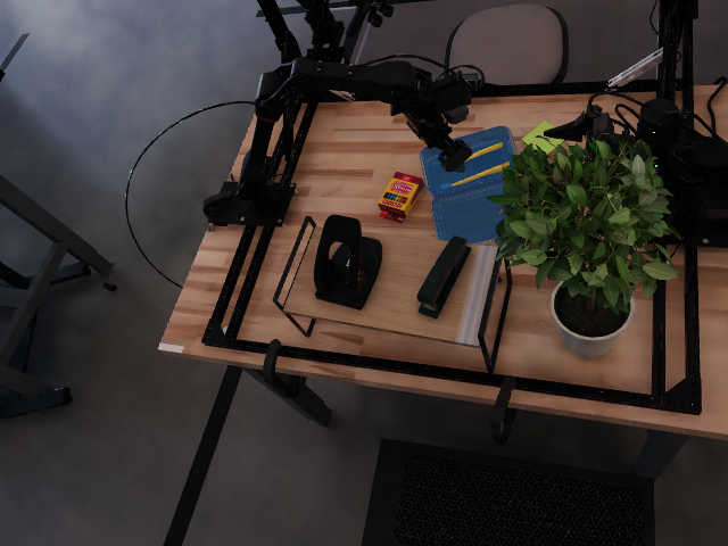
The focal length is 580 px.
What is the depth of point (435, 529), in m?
1.278
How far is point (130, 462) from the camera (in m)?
2.184
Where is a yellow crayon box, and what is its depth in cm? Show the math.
Position in the image: (408, 193)
Edge pixels: (386, 219), (411, 175)
Size in pixels = √((411 − 386)² + (219 − 175)²) = 51 px
Actual size ≈ 12.0 cm
Depth = focal length × actual size / size in pixels = 580 × 12.0 / 51 = 136.5 cm
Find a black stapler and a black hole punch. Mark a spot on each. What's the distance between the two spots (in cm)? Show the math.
Black stapler: pixel (439, 282), depth ≈ 101.1 cm
Black hole punch: pixel (364, 253), depth ≈ 113.3 cm
Difference across the image ≈ 14.2 cm
Depth difference = 113.3 − 101.1 = 12.2 cm
Straight-line distance = √(difference across the image² + depth difference²) = √(14.2² + 12.2²) = 18.7 cm
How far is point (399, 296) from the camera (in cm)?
108.2
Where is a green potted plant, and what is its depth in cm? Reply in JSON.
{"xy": [593, 313], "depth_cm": 99.6}
